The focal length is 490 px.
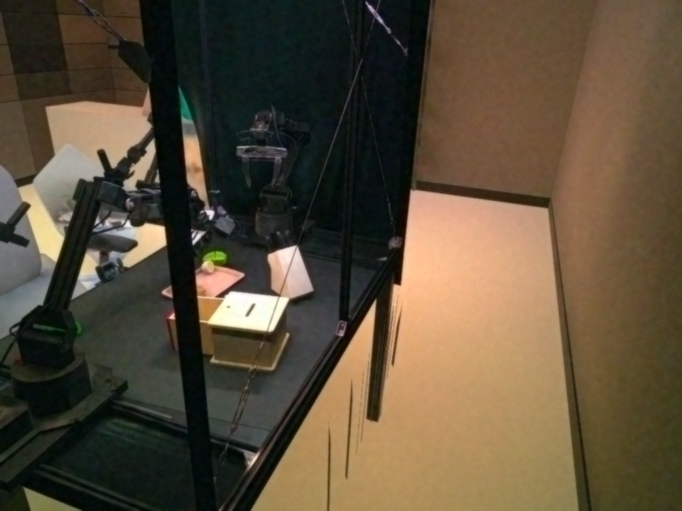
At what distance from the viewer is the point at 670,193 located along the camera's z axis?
1.396 metres

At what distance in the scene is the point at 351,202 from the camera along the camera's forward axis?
1098 mm

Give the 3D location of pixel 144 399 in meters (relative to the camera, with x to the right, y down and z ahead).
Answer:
(-0.402, 0.295, 1.013)

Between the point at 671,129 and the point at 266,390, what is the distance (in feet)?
4.609

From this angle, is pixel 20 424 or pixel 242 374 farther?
pixel 242 374

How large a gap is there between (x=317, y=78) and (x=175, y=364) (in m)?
1.037

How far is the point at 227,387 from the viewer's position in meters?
1.057

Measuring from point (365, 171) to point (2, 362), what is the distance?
1.183 meters

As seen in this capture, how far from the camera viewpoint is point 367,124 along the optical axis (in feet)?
5.384

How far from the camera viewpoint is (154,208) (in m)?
1.875

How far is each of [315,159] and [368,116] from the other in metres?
0.293

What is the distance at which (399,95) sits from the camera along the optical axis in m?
1.579

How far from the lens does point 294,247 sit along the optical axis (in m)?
1.407

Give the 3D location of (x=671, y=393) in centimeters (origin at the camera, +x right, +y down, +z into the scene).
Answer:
(76.1, 31.8, 113.7)

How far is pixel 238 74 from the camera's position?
1727mm

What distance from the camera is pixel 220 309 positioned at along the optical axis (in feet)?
3.717

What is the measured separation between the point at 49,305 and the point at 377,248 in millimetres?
1089

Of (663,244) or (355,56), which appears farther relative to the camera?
(663,244)

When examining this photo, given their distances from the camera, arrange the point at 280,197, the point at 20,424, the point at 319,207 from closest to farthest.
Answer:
the point at 20,424 → the point at 280,197 → the point at 319,207

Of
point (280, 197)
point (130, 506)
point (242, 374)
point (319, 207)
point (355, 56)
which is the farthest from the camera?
point (319, 207)

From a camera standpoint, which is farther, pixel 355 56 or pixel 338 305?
pixel 338 305

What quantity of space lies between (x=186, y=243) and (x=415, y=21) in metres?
1.176

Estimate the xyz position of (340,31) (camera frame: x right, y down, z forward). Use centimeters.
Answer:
(-0.3, -71.0, 156.6)
